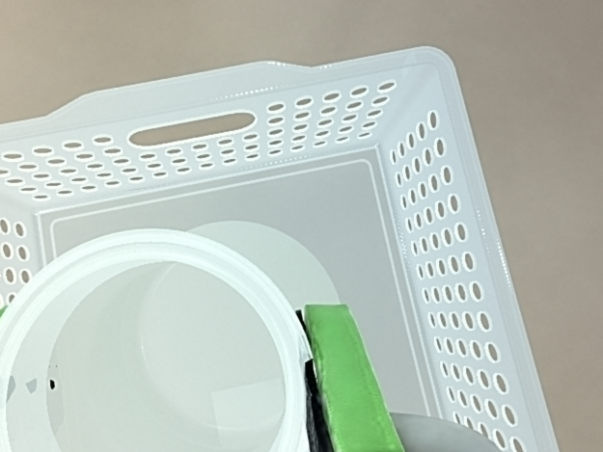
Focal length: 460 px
In this picture, how far from the camera is point <592, 103> (inches)?
=> 10.5 inches
Range to point <531, 148> (inches)?
=> 10.2 inches
Let me know the depth of point <565, 96>. Give it in inches.
=> 10.5 inches
Under 5 inches from the camera, point <561, 160>?
=> No
Less than 6 inches between the lens and point <534, 304>?
=> No
Let me know whether point <589, 204> is farther from the camera than 4 inches.
=> Yes
